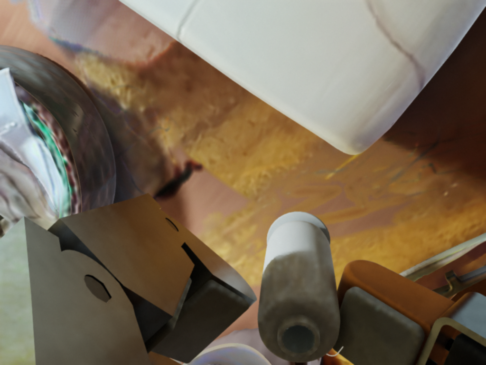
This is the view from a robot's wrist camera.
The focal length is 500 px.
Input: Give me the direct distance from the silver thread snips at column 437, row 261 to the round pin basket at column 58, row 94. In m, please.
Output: About 0.20 meters.
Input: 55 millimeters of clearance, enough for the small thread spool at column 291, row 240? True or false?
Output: true
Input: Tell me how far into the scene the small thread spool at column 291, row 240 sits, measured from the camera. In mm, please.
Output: 171 millimeters or so.
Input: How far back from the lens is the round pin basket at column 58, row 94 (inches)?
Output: I'd estimate 9 inches.
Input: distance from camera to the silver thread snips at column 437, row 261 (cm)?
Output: Roughly 24 centimeters.
